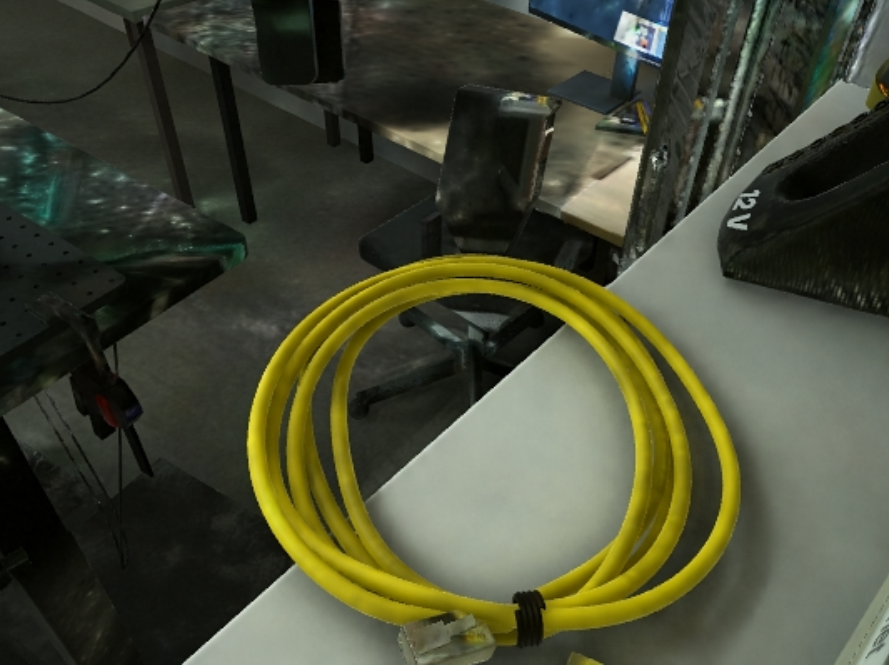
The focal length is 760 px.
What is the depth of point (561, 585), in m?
0.20
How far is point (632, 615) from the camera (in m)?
0.19
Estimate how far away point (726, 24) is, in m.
0.80
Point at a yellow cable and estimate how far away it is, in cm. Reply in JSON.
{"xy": [451, 619], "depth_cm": 18.4}
